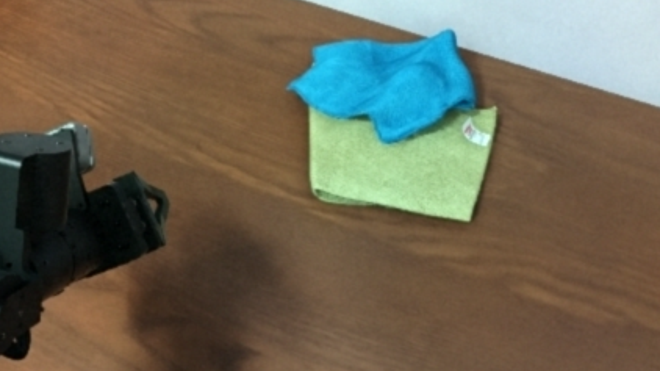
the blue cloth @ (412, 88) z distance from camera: 106.1 cm
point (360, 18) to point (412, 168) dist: 30.9 cm
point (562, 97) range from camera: 112.4 cm
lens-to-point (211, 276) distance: 92.0 cm
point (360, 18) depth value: 123.5 cm
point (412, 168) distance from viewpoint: 101.1 cm
